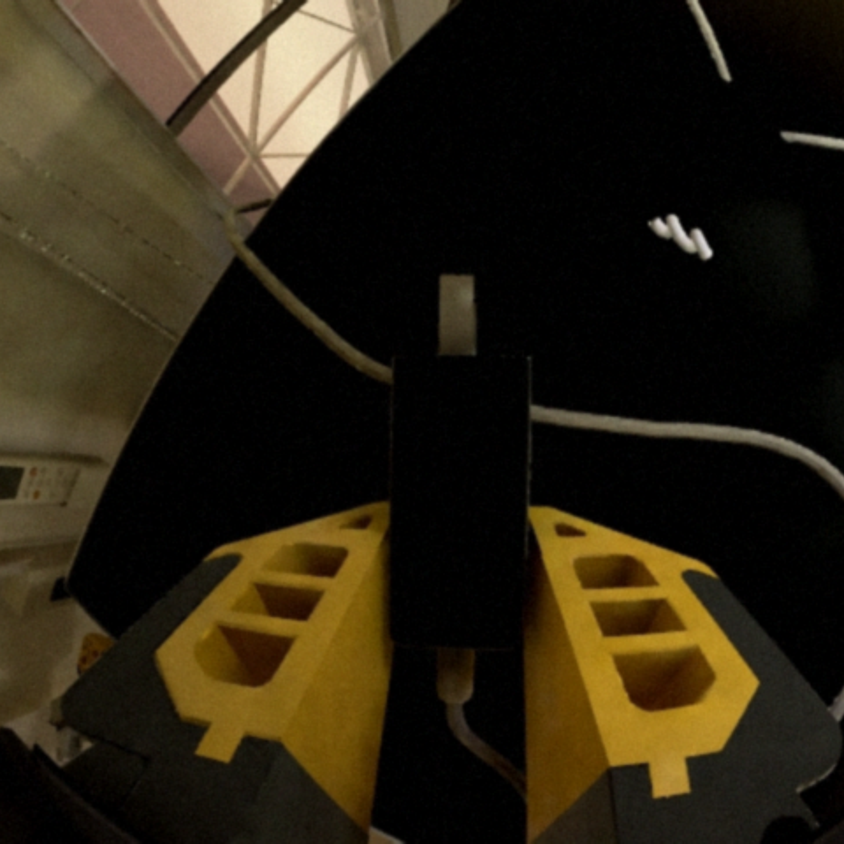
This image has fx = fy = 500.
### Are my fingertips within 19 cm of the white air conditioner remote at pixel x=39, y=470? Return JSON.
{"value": false}

